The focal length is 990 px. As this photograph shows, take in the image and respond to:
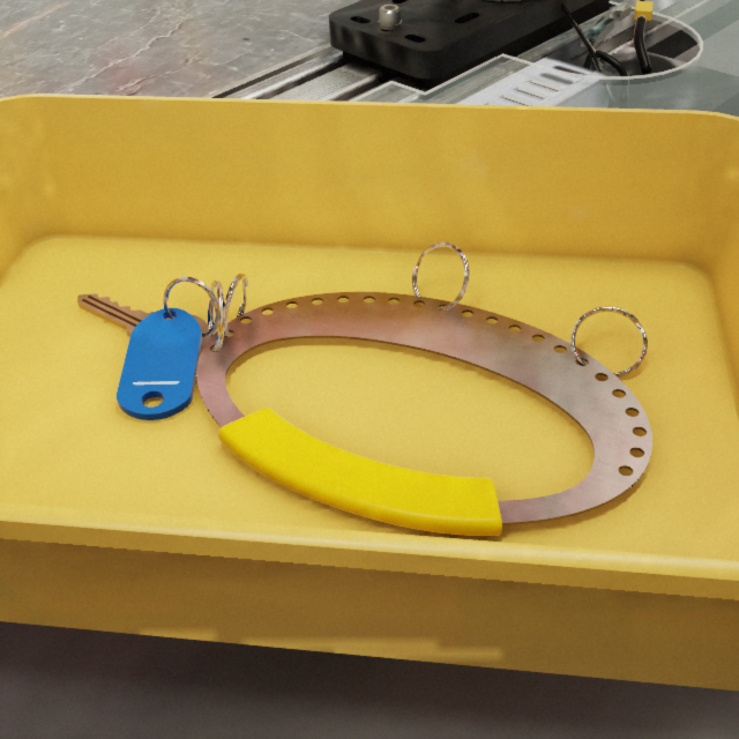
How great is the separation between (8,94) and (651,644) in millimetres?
405

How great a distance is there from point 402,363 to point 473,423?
0.112 feet

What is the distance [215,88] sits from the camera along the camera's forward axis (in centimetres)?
47.3

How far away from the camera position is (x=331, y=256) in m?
0.35

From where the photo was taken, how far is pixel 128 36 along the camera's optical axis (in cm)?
52.8

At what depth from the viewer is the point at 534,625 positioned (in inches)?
7.94

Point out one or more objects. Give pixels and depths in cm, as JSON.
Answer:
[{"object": "blue key tag", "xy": [156, 352], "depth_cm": 30.3}]

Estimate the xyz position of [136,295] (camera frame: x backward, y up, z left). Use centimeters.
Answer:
(-33.6, 2.5, 7.9)

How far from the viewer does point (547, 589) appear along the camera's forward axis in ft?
0.62

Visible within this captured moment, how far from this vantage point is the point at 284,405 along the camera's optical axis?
0.29 metres

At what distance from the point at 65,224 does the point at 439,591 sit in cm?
23.2

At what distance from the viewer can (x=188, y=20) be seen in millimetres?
543

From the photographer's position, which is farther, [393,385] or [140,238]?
[140,238]

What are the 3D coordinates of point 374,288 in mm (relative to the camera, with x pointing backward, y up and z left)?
(-335, 28, -2)

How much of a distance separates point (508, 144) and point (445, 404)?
9.7 centimetres

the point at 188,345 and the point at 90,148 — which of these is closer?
the point at 188,345

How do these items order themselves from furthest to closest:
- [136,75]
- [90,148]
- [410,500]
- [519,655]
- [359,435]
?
1. [136,75]
2. [90,148]
3. [359,435]
4. [410,500]
5. [519,655]

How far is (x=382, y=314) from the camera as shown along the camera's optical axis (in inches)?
12.48
